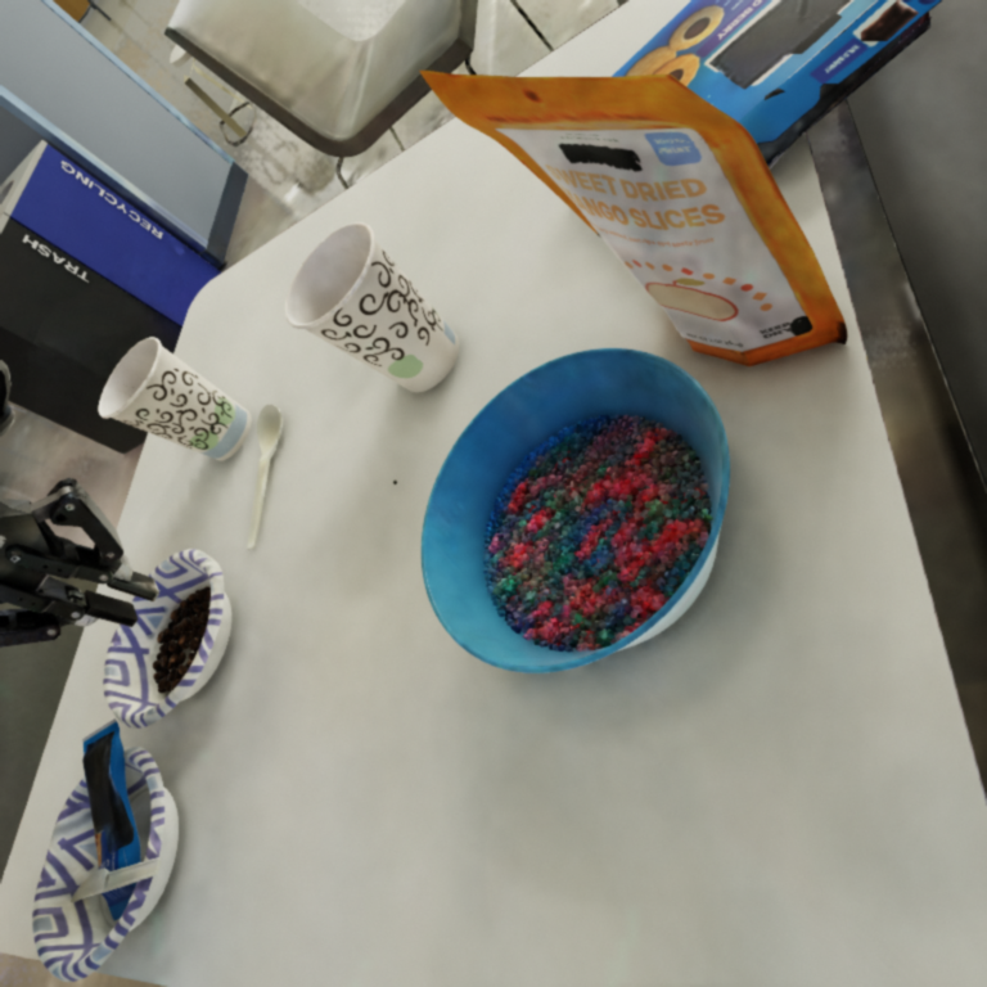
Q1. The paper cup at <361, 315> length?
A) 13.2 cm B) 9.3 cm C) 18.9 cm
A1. A) 13.2 cm

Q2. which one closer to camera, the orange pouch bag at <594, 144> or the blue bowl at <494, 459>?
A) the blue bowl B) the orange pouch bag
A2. B) the orange pouch bag

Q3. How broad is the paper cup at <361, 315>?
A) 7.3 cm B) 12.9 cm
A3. A) 7.3 cm

